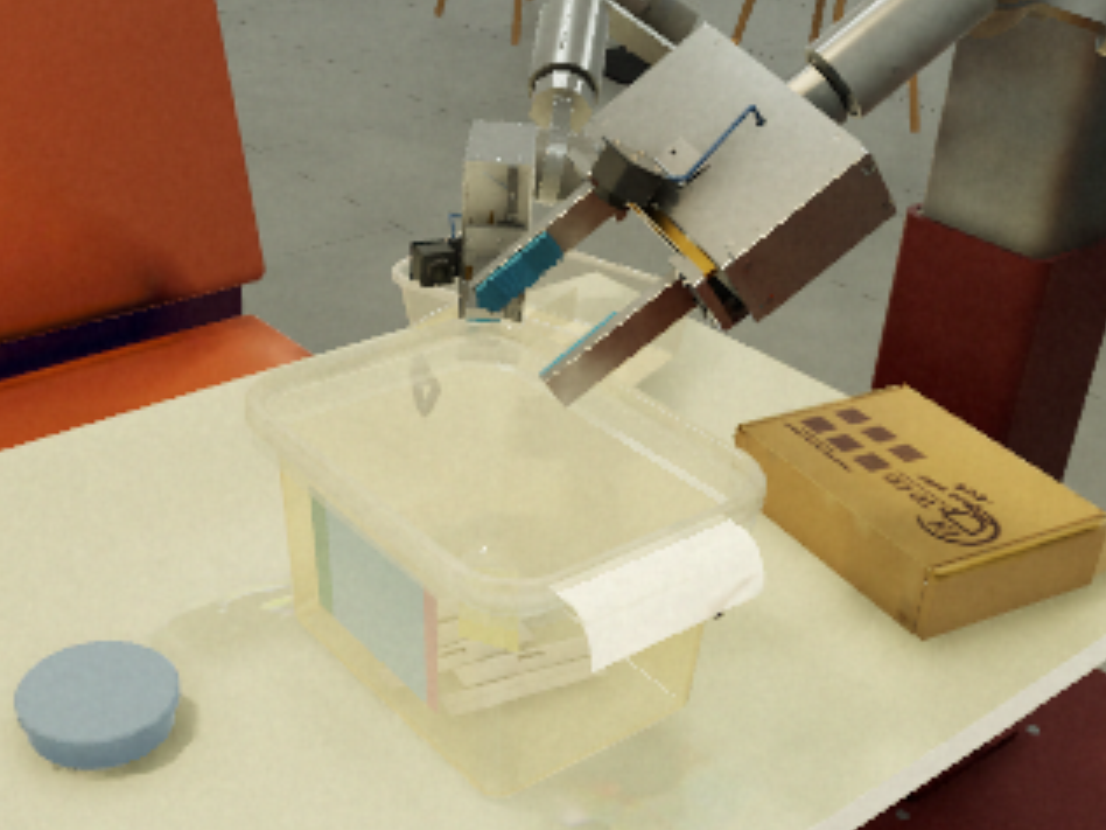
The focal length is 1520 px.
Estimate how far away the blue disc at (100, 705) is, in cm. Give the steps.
True size ≈ 8.6 cm
Opposite edges: (14, 705), (177, 705)
Size in the image = 177 − 14 = 163 px
Distance = focal length × true size ÷ size in the image = 1520 × 8.6 ÷ 163 = 80.2 cm
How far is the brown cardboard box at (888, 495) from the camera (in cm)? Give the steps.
True size ≈ 22.4 cm
Opposite edges: (763, 416), (1049, 598)
Size in the image = √((1049 − 763)² + (598 − 416)²) = 339 px
Distance = focal length × true size ÷ size in the image = 1520 × 22.4 ÷ 339 = 100.4 cm
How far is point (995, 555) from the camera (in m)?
0.921
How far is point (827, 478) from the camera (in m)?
0.991
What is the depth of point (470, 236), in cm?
98.4
